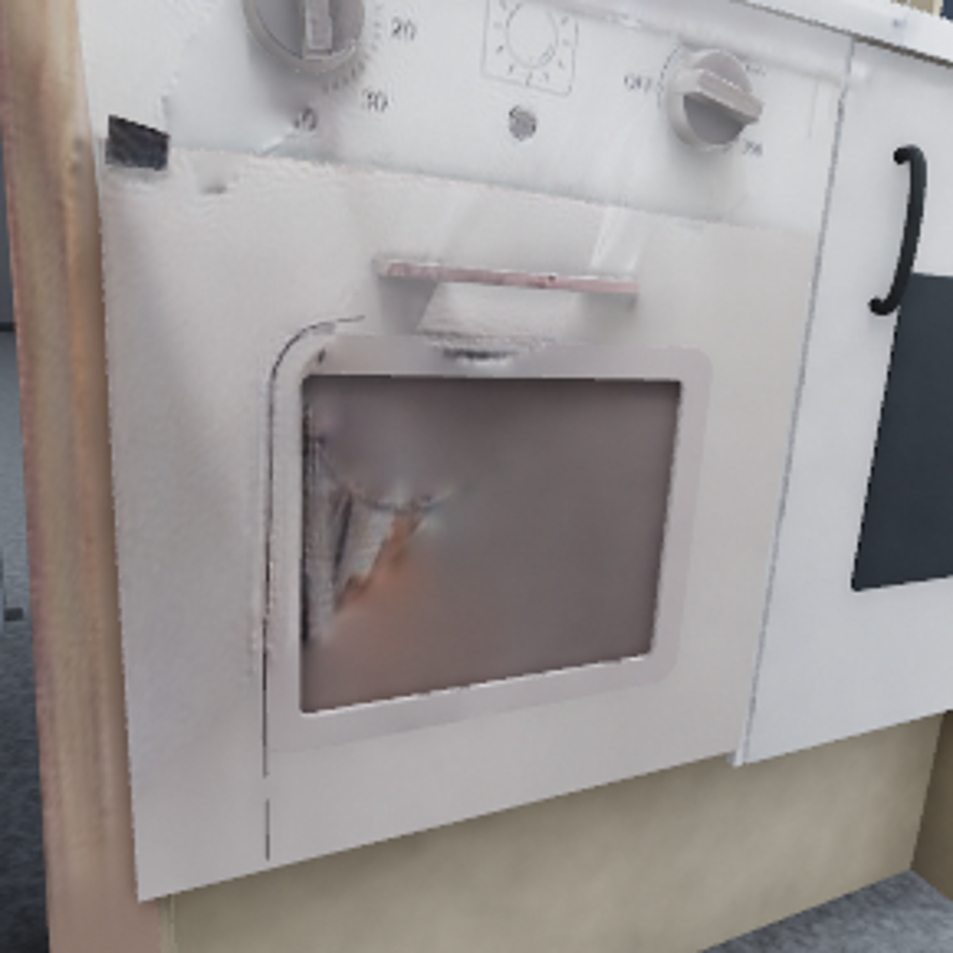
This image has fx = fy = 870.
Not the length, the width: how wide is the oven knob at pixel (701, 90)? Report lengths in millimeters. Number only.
44
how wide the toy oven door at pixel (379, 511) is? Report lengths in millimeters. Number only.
327
